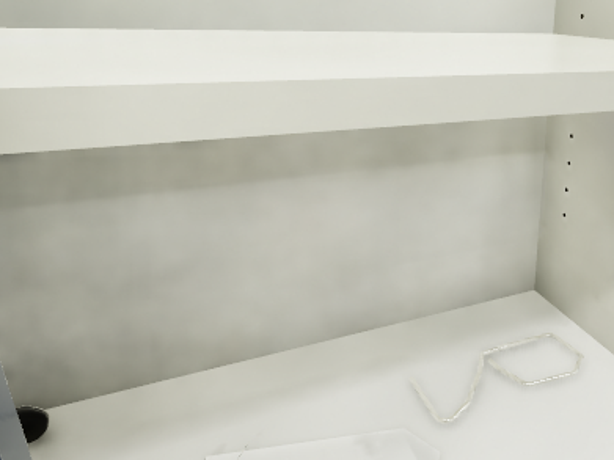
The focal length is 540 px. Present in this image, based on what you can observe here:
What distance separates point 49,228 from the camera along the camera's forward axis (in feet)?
1.777

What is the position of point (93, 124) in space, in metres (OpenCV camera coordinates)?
(-0.059, -0.033, 0.196)

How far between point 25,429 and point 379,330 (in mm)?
318

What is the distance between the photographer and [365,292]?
24.49 inches

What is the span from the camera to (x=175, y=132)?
0.657 feet

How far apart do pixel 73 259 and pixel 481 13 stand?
1.447ft

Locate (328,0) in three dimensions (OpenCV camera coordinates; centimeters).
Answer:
(2.8, -21.0, 50.3)

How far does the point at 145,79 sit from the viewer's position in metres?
0.205

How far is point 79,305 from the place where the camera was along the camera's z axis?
22.47 inches

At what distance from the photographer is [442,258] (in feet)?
2.051

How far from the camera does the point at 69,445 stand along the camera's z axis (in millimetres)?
551

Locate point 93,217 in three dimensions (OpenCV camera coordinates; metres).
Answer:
(-0.162, -0.013, 0.544)

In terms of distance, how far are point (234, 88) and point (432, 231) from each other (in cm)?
44.9

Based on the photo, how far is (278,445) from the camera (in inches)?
19.76

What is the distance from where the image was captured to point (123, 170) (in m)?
0.533
